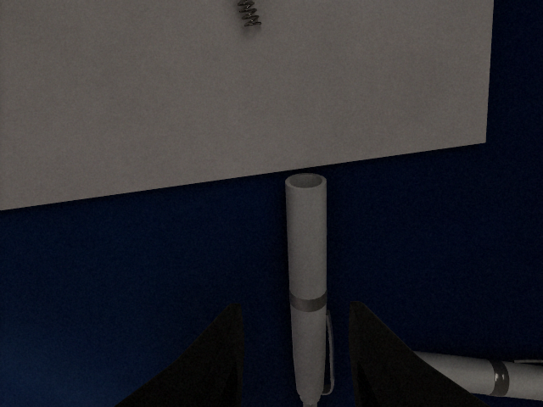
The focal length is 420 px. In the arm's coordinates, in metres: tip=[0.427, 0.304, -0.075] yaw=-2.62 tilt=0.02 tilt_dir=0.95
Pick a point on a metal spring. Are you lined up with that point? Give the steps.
Metal spring: at (245, 18)
Where the gripper would land: (295, 283)
Gap right in the picture ≈ -0.010 m
Gap up in the picture ≈ 0.073 m
Picture right, in the arm's axes = (cos(yaw), sin(yaw)) = (cos(-2.62), sin(-2.62)) = (-0.867, -0.498)
Picture up, in the arm's axes = (-sin(yaw), cos(yaw)) = (0.498, -0.867)
Move = gap right · picture right + gap up · picture up = -0.010 · (-0.867, -0.498) + 0.073 · (0.498, -0.867) = (0.045, -0.058) m
Goal = tip + move = (0.427, 0.304) + (0.045, -0.058) = (0.472, 0.246) m
Length of the move = √(0.045² + (-0.058)²) = 0.073 m
Lined up (within 0.02 m)? 0.073 ≥ 0.02, so no
